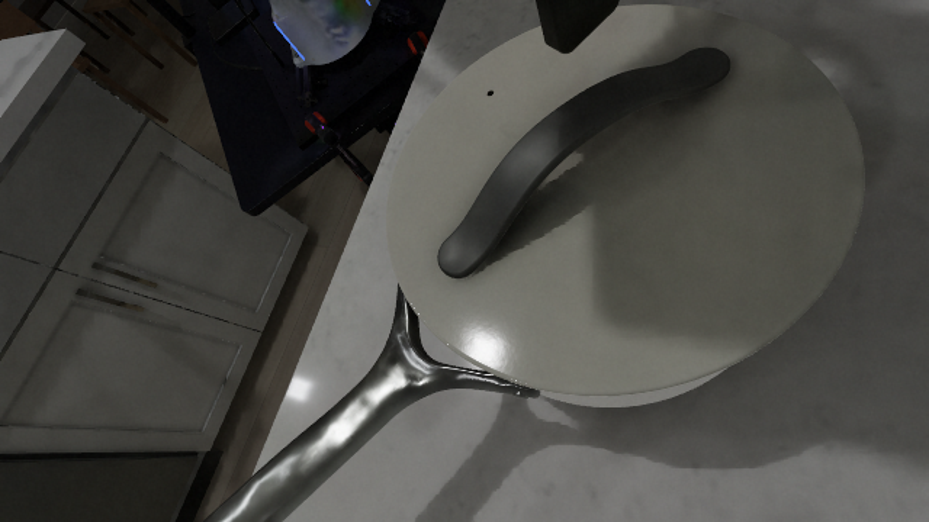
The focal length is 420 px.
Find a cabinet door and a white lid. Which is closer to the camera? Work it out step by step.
Cabinet door: at (161, 250), depth: about 117.9 cm
White lid: at (514, 206), depth: about 17.1 cm
Compare the depths: 17.1 < 117.9
Answer: white lid
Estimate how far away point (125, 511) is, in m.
1.163
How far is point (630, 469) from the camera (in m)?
0.239
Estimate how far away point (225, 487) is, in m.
1.416
